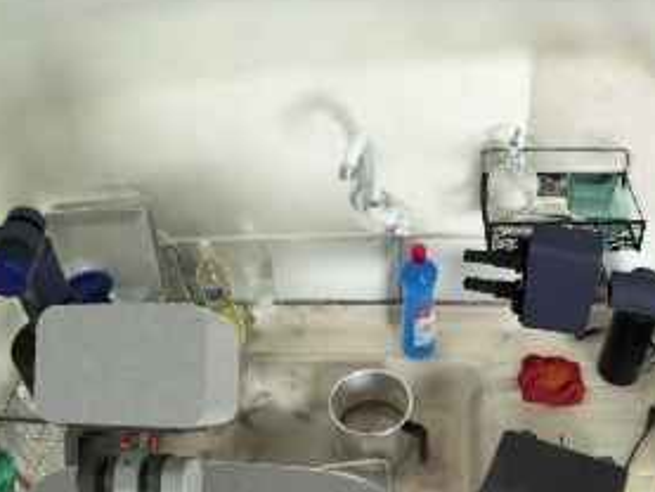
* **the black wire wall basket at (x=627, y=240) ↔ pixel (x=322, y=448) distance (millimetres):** 681
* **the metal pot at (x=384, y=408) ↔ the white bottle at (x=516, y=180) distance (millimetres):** 507
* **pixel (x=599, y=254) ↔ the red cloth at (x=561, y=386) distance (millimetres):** 546
